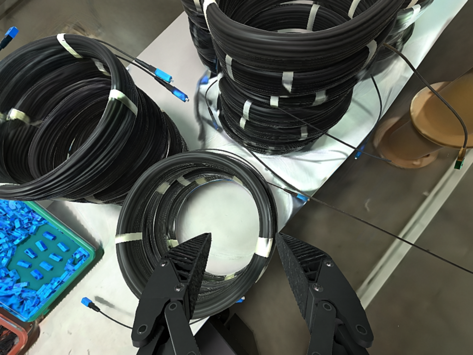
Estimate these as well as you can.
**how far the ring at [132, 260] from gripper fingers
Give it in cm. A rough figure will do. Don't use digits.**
twenty centimetres

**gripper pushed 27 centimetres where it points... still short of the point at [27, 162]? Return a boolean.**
false

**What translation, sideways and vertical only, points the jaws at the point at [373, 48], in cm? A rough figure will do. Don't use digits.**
sixteen centimetres right and twenty centimetres up

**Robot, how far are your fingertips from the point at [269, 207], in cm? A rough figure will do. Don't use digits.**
nine centimetres

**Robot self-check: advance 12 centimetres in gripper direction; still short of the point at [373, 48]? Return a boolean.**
false

